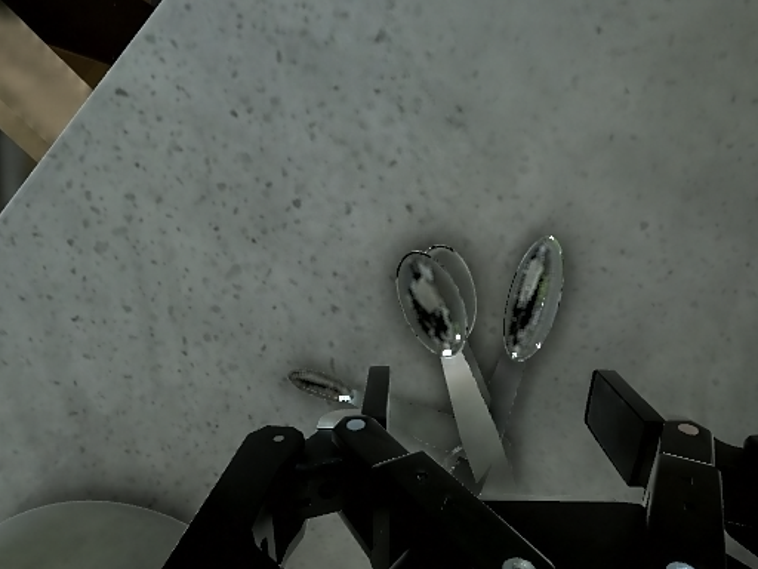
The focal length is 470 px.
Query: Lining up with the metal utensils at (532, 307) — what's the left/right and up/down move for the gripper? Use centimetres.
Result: 2.4 cm right, then 1.8 cm up.
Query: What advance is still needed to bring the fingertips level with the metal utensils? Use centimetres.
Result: 3.4 cm.
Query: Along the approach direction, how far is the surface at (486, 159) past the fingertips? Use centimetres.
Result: 3.9 cm.
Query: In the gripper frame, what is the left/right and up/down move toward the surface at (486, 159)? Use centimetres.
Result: 0.2 cm right, then 7.5 cm up.
